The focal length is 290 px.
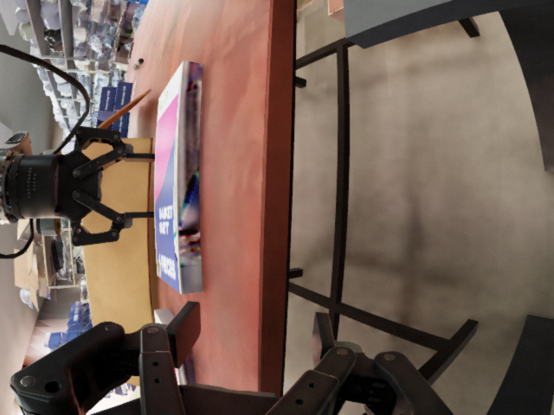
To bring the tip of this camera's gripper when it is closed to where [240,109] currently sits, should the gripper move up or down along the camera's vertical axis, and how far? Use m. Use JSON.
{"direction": "up", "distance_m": 0.130}

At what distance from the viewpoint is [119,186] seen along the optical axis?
371 millimetres

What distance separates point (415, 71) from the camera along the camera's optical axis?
3.376 ft

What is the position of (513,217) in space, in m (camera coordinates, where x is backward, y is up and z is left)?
(-0.745, -0.034, -0.807)

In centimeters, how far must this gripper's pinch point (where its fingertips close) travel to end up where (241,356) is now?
5.7

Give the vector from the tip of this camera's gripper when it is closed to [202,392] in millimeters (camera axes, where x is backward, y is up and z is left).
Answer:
(80, 5, 12)

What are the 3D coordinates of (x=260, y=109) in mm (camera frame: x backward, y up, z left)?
(-164, 58, 10)

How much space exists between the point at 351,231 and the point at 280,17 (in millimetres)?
1276

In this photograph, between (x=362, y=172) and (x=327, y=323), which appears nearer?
(x=327, y=323)

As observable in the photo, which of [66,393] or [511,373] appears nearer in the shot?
[66,393]

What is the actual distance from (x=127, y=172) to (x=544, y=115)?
559 millimetres

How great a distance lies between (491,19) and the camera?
70.7 centimetres

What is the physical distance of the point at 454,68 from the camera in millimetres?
884

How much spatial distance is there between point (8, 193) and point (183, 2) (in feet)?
1.203

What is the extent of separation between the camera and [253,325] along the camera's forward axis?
0.172 metres

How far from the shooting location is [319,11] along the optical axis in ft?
4.787

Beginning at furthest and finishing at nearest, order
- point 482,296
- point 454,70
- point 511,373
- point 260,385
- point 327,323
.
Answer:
point 454,70 > point 482,296 > point 511,373 > point 260,385 > point 327,323

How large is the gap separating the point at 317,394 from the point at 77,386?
93 millimetres

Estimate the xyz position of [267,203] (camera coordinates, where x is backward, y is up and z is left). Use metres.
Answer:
(-0.164, 0.002, 0.005)

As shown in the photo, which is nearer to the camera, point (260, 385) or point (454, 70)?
point (260, 385)

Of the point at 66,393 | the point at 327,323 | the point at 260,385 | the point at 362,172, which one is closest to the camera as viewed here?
the point at 66,393

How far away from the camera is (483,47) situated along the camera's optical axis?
0.765 metres

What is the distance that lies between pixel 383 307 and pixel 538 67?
4.055 feet

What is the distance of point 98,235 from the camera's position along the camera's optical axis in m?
0.282

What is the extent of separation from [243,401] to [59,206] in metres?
0.307

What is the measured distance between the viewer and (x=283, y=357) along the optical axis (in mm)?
267

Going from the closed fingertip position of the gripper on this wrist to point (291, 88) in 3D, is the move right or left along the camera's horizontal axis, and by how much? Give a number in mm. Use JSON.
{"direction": "right", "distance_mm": 20}
